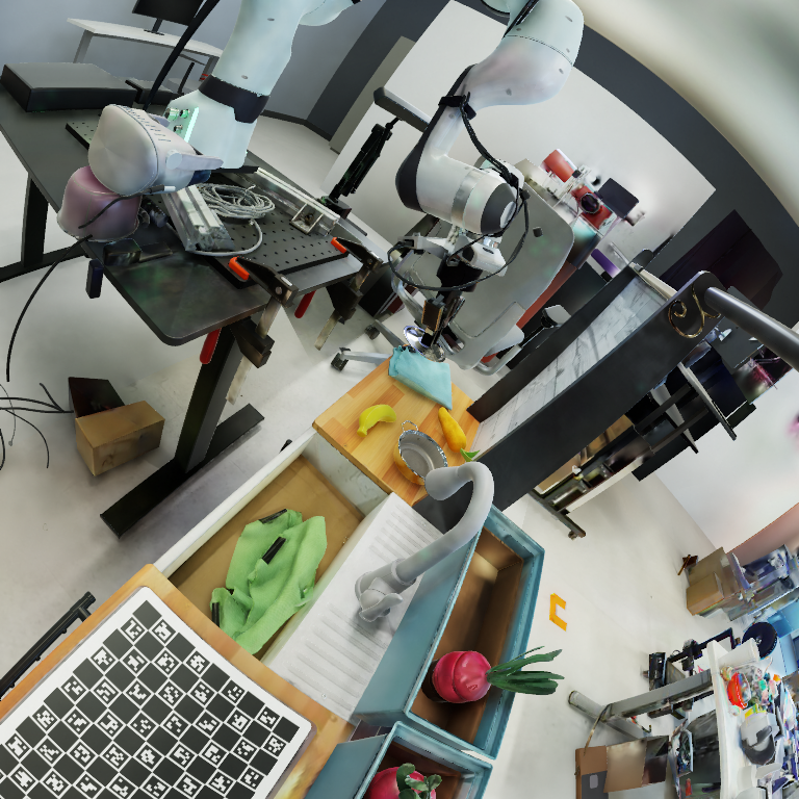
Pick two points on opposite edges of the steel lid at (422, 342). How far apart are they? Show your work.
True size ≈ 9.7 cm
Edge pixels: (404, 327), (443, 360)
Apparent size = √((443 − 404)² + (360 − 327)²) = 51 px
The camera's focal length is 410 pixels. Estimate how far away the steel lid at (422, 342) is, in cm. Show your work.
Depth = focal length × true size ÷ apparent size = 410 × 9.7 ÷ 51 = 78.0 cm
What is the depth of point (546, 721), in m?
1.04
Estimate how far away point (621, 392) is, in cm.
41.1
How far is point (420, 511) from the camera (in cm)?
59.7
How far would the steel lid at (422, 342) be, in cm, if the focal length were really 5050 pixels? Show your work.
Depth = focal length × true size ÷ apparent size = 5050 × 9.7 ÷ 51 = 960.5 cm
